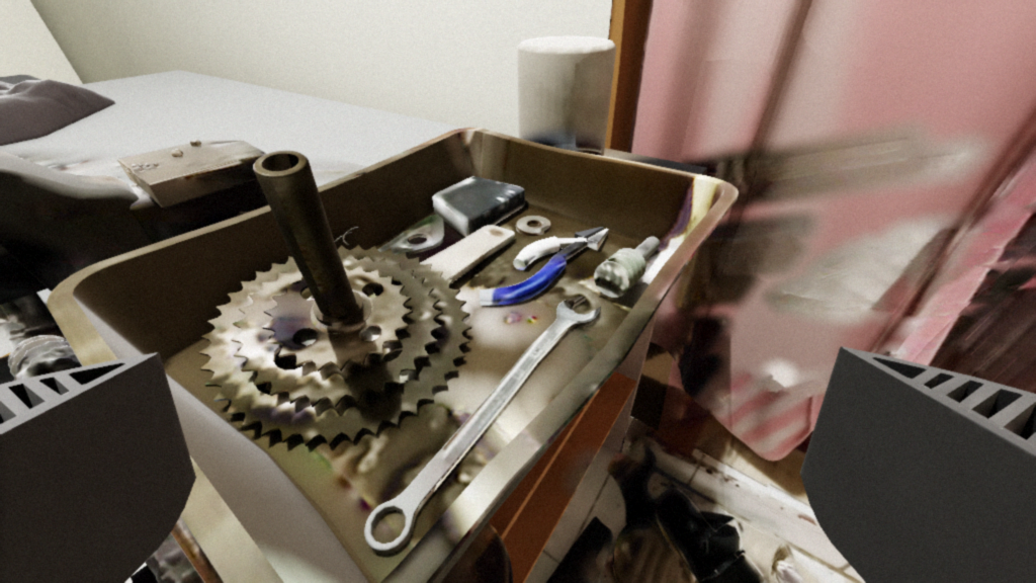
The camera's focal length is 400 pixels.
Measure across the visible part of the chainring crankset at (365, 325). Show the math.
Physical size ≈ 16.9 cm
Edge pixels: (245, 281), (456, 359)
Size in the image = √((456 − 245)² + (359 − 281)²) = 225 px
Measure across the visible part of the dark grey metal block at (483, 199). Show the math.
Physical size ≈ 9.1 cm
Edge pixels: (443, 218), (515, 185)
Size in the image = √((515 − 443)² + (218 − 185)²) = 79 px
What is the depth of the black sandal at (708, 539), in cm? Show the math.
Physical size ≈ 13.1 cm
Edge pixels: (680, 558), (733, 523)
Size in the image = √((733 − 680)² + (558 − 523)²) = 64 px
Depth = focal length × physical size / size in the image = 400 × 13.1 / 64 = 81.9 cm
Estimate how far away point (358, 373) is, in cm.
24.6
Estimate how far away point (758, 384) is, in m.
0.769
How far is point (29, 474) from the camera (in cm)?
4.2
